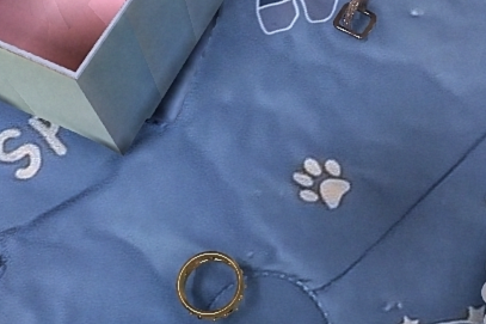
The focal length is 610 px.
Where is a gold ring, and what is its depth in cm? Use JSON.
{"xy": [209, 256], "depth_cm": 21.7}
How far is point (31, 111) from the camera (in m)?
0.245
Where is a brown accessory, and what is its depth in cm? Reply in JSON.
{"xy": [358, 0], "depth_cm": 24.6}
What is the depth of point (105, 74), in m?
0.208
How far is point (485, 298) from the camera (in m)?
0.215
